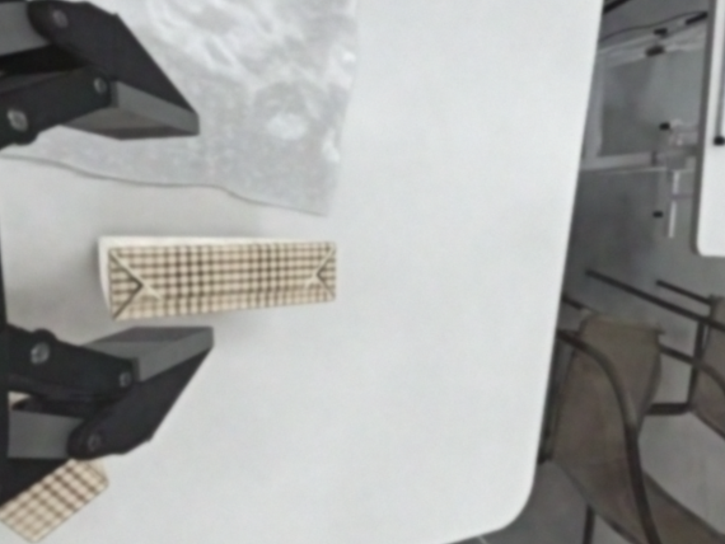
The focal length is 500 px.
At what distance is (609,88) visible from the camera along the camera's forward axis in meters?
1.750

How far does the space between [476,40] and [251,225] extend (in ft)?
0.845

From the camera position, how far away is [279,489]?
0.374m

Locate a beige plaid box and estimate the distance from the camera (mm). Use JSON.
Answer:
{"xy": [141, 291], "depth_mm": 213}

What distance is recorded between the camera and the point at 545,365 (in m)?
0.516

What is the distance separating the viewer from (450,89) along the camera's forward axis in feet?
1.367

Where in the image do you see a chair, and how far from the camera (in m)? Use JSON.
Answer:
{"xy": [606, 379], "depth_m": 1.210}

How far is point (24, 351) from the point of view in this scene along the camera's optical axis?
0.098 meters

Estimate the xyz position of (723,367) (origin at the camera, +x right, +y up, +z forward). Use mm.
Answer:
(1192, -317, 1534)

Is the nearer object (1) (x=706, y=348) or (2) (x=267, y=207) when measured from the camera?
(2) (x=267, y=207)

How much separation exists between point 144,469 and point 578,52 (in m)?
0.529

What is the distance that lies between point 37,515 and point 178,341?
0.126 m

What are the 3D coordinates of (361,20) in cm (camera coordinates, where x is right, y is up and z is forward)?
(0.2, 18.6, 36.9)

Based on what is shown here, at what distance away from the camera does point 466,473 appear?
471mm

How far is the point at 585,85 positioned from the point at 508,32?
4.84 inches

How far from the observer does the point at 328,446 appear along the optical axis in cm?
39.2

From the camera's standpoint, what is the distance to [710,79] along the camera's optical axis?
0.832m

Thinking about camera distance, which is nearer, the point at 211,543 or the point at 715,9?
the point at 211,543

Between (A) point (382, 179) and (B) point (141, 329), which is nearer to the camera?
(B) point (141, 329)
